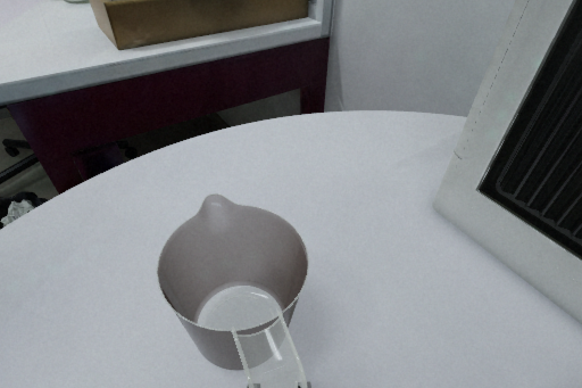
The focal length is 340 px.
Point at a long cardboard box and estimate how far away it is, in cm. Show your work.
Location: (184, 13)
Edge pixels: (95, 18), (308, 1)
Size in the image = √((308 − 95)² + (18 − 1)²) = 214 px
Real size ≈ 46.2 cm
Depth = focal length × real size / size in the image = 340 × 46.2 / 214 = 73.4 cm
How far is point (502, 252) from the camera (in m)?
0.290
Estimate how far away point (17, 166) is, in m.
1.452
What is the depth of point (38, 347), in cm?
23.7
